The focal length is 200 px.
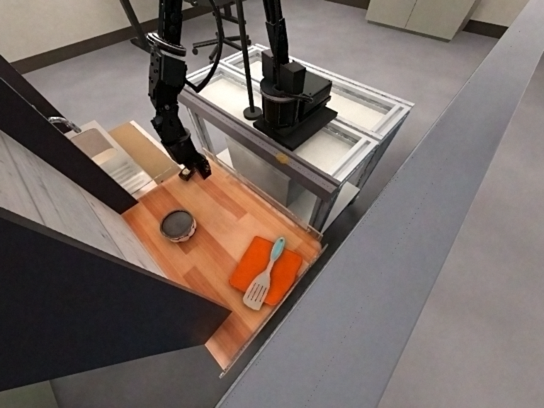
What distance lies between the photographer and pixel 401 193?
0.176 m

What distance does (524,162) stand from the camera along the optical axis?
1205 millimetres

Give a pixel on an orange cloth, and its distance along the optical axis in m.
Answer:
(256, 265), 0.377 m

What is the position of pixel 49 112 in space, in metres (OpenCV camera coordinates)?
(-0.679, -0.277, 0.596)

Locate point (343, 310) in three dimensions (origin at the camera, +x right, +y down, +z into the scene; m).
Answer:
(0.047, 0.070, 0.128)

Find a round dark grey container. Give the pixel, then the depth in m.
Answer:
(182, 227), 0.402 m

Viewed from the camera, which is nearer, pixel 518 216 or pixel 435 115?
pixel 518 216

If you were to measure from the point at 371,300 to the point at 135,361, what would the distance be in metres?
0.980

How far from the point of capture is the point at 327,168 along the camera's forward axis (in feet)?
1.645

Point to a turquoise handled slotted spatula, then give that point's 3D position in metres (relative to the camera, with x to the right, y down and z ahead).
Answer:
[265,281], at (-0.011, 0.142, 0.357)

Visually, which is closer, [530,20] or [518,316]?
[530,20]

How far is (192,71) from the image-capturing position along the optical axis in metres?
1.898

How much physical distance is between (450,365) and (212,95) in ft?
4.226

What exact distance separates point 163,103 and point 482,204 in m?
1.510

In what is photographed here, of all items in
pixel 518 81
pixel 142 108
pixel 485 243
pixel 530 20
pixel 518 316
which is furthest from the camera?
pixel 142 108

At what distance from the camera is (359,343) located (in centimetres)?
11.9

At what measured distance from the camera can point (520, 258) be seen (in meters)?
0.901

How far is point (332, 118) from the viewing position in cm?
53.5

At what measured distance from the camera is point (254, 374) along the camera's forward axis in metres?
0.112

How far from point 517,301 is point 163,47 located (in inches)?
55.80
